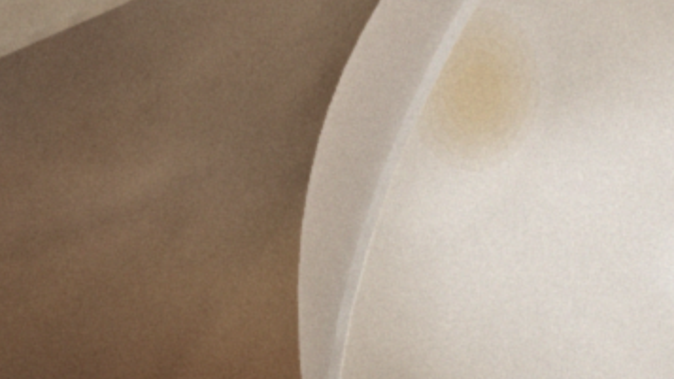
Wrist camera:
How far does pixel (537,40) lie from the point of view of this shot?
20.0 centimetres
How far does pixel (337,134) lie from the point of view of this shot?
11.6 centimetres
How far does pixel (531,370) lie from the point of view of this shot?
21.3 centimetres
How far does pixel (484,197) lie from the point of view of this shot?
21.2 centimetres
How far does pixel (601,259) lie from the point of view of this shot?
22.4 centimetres
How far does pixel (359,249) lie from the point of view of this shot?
9.8 centimetres
